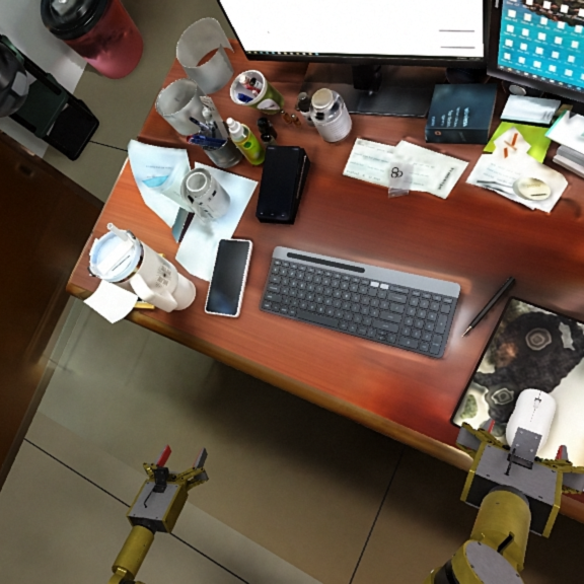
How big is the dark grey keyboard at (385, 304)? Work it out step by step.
Real span ≈ 35.9 cm
Edge pixels: (267, 273), (451, 322)
Span in pixels = √((451 - 267)² + (322 - 273)²) = 190 px
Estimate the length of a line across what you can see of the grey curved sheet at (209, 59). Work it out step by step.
Real span ≈ 15.5 cm
Edge pixels: (189, 26), (225, 85)
Span in pixels = √((225 - 189)² + (85 - 26)²) = 69 px
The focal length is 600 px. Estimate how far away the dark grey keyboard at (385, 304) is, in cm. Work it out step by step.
Depth = focal length · real span / span in pixels = 600 · 35.9 / 190 = 113.4 cm
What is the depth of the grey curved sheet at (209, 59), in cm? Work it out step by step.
Depth = focal length · real span / span in pixels = 600 · 15.5 / 69 = 134.8 cm
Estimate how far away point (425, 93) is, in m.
1.172
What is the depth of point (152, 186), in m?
1.403
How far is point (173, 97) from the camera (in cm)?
137.6
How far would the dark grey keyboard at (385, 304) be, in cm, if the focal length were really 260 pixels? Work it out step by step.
Depth = focal length · real span / span in pixels = 260 · 35.9 / 190 = 49.1 cm
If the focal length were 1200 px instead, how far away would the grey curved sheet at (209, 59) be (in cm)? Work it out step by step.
Depth = focal length · real span / span in pixels = 1200 · 15.5 / 69 = 269.6 cm
